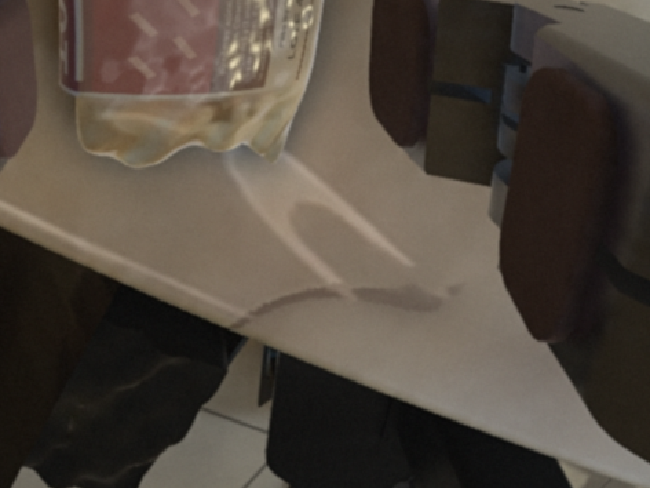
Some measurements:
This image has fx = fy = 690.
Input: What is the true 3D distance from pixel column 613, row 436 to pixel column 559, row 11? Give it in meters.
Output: Estimated: 0.060 m.
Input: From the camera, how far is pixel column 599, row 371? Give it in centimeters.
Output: It's about 6.9 cm away.
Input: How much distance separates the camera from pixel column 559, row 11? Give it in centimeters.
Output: I'd estimate 9.5 cm.
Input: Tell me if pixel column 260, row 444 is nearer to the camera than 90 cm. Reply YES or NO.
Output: NO
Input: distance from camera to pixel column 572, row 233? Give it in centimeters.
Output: The depth is 7.0 cm.
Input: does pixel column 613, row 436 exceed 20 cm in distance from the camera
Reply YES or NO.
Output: NO
